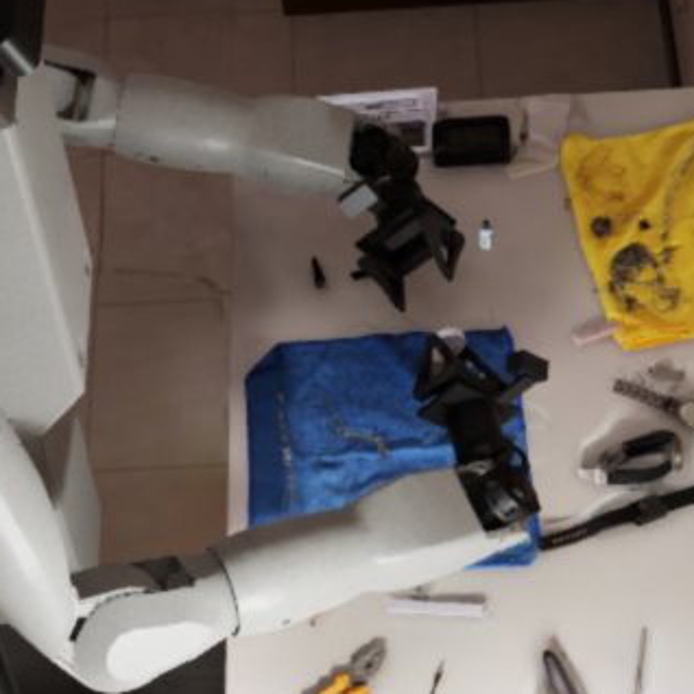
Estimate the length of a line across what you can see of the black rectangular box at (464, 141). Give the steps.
True span ~ 9.8 cm
Endpoints: (432, 144), (510, 138)
Span in the image = sqrt((510 - 432)**2 + (144 - 138)**2) = 78 px
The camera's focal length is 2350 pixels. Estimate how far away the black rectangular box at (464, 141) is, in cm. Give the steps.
Distance = focal length * true span / span in the image = 2350 * 9.8 / 78 = 295.3 cm
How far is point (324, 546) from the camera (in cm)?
237.7
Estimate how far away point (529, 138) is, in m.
2.980
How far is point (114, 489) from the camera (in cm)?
373.1
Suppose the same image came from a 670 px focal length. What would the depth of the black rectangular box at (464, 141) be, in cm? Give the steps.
Distance = focal length * true span / span in the image = 670 * 9.8 / 78 = 84.2 cm
